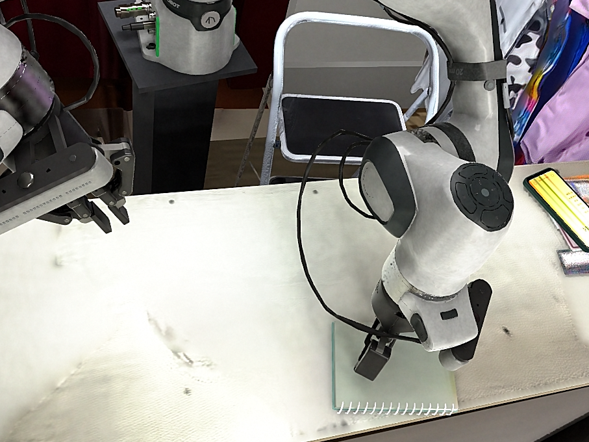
- The spot at pixel (x=10, y=123) — depth?
- Roughly 493 millimeters.
- Between the smartphone seen at (x=576, y=223) and the spot at pixel (x=471, y=58), how far is it?
- Roughly 548 millimeters.
- From the camera, how far is the smartphone seen at (x=576, y=223)?
- Roughly 1078 millimeters.
- distance camera the spot at pixel (x=398, y=341)
- Roughly 878 millimeters.
